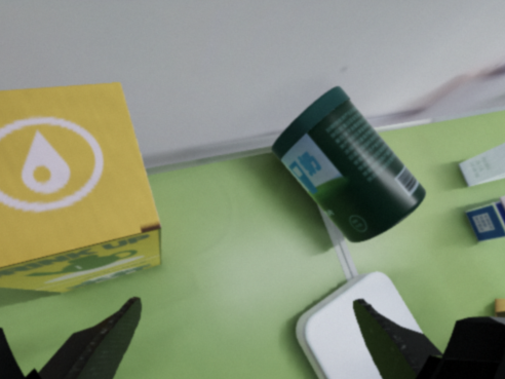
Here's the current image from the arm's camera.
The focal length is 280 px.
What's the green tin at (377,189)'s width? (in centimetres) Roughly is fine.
13 cm.
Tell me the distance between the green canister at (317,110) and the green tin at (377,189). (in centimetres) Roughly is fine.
10 cm.
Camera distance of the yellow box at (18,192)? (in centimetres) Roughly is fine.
14 cm.
